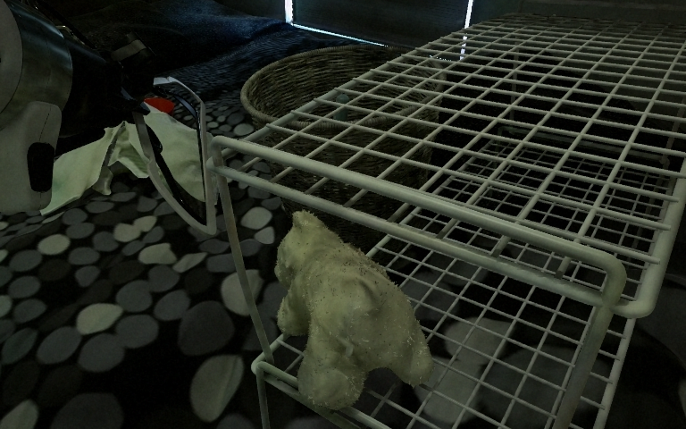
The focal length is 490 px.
Check whether the distance from the camera to the wicker basket at <254, 105> is below 300 millimetres. Yes or no?

no

Between the white hanger at <159, 185> and the plush toy at <353, 291>, how far is it?

around 173 millimetres

The white wire shelf rack at <350, 412> — depth?

around 340 millimetres

At what distance from the camera does the white hanger at <159, 185> appear?

around 379 millimetres

How far is the wicker basket at <254, 105> to the white wire shelf rack at <350, 412>?

around 444 millimetres

What depth would a depth sensor at the camera report for the plush toy at <353, 291>?

around 335 millimetres

How much further away from here is point <133, 10> than point <269, 205>?

around 814 millimetres

Find the depth of point <455, 424>.

around 345 millimetres

